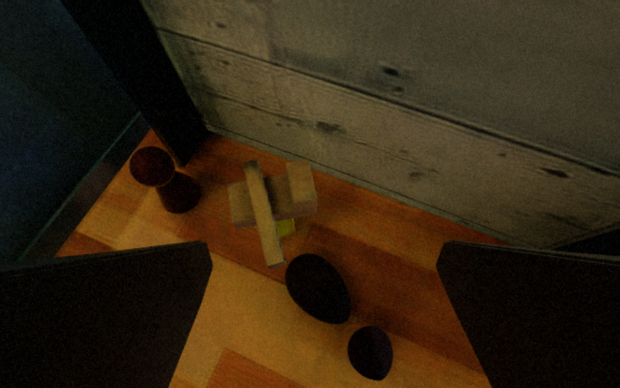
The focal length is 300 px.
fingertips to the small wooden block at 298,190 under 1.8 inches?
nope
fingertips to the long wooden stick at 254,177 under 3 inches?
nope
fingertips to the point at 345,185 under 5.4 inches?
nope
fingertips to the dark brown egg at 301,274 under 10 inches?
yep
